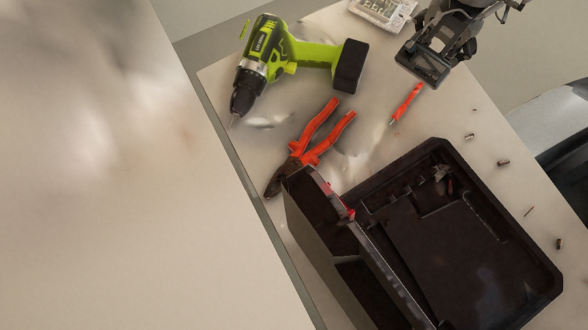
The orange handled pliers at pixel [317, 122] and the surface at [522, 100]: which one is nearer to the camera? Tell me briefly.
Going with the orange handled pliers at pixel [317, 122].
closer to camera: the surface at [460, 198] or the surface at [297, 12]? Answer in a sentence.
The surface at [460, 198] is nearer.
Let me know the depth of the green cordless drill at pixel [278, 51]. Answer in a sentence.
It's about 77.0 cm away.
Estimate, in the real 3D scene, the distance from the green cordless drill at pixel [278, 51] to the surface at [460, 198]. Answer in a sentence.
The distance is about 38.9 cm.
